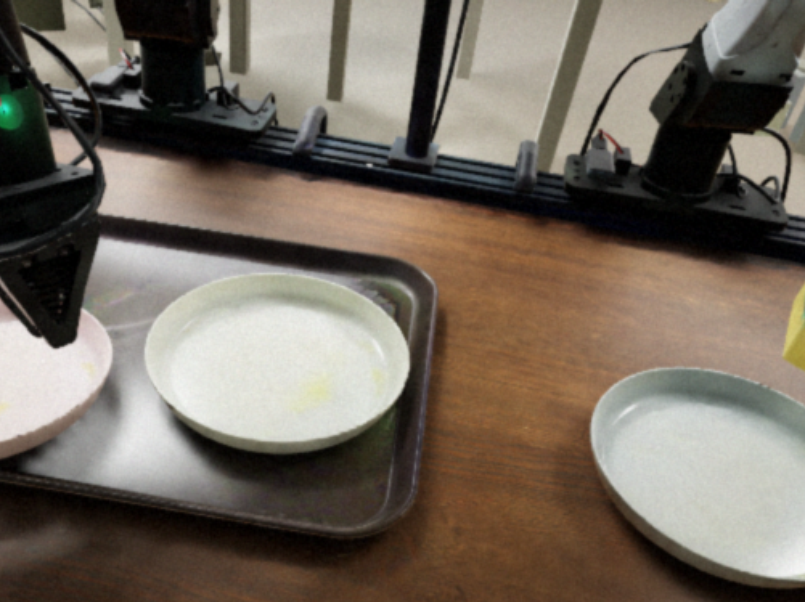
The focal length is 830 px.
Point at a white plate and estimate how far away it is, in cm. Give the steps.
Location: (280, 374)
Endpoints: (146, 363), (409, 363)
Size in the image = 409 - 146 = 263 px
True size ≈ 18.4 cm
Distance = focal length * true size / size in the image = 830 * 18.4 / 263 = 58.1 cm
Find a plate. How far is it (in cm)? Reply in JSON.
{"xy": [675, 442], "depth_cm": 57.1}
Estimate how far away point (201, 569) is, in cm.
46.9
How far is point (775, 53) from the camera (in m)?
0.63
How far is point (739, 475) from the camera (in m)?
0.55
